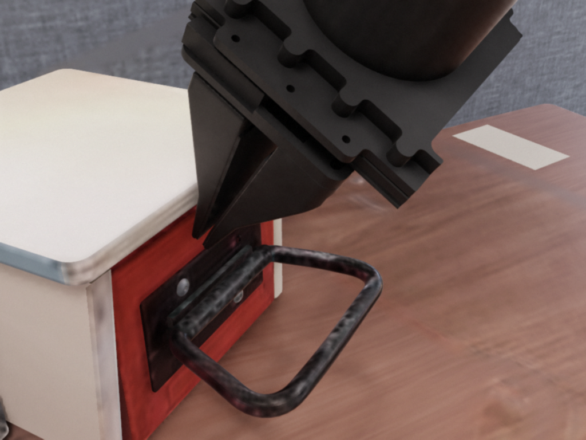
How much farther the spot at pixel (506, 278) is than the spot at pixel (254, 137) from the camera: 14.9 cm.
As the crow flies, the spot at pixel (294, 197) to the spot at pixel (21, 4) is 24.9 cm.
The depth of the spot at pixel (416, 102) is 17.6 cm.
